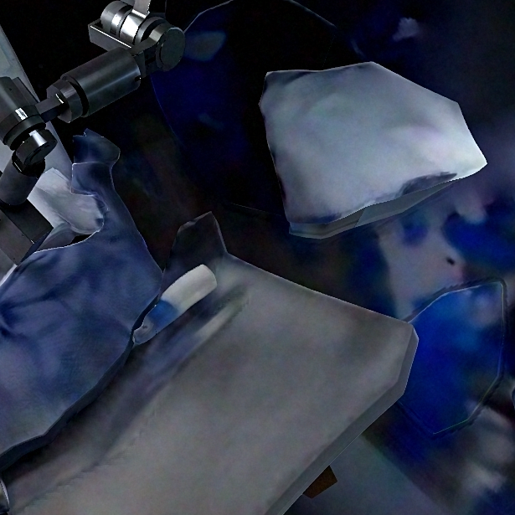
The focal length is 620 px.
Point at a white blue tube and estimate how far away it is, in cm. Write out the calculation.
Location: (179, 294)
Edge pixels: (146, 322), (212, 272)
Size in pixels = √((212 - 146)² + (322 - 272)²) = 83 px
Actual size ≈ 15.2 cm
Distance = focal length · actual size / size in pixels = 620 · 15.2 / 83 = 113.5 cm
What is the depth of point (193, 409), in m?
1.032
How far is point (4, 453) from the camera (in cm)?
103.0
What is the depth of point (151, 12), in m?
0.870
